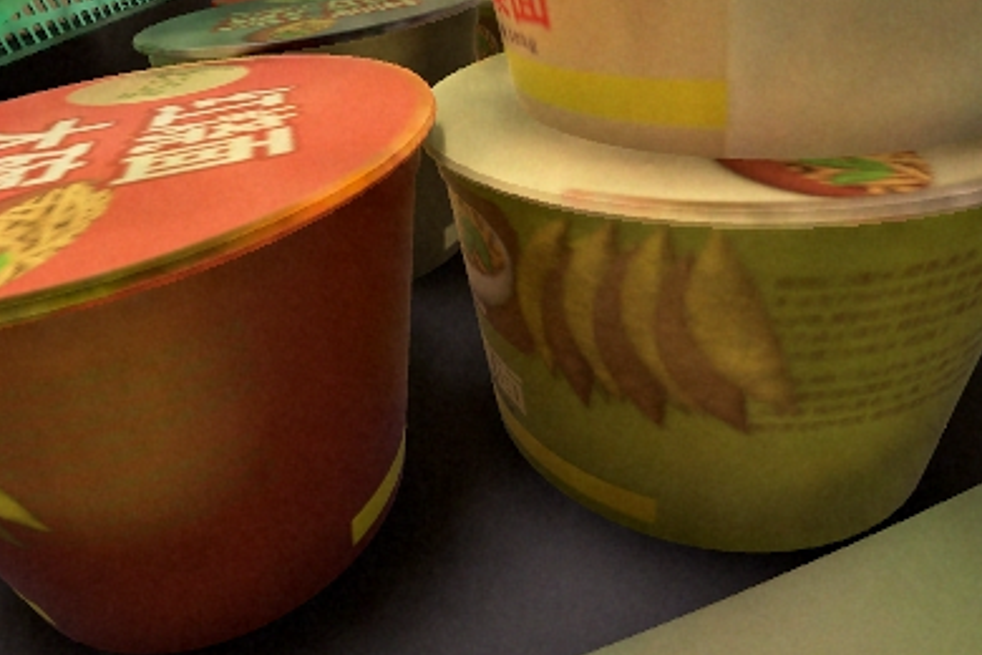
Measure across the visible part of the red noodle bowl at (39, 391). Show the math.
True span ≈ 14.0 cm
Edge pixels: (35, 93), (129, 654)
Apparent span = √((129 − 35)² + (654 − 93)²) = 569 px
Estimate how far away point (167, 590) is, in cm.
13.3
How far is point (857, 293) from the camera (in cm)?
11.1
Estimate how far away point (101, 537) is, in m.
0.121
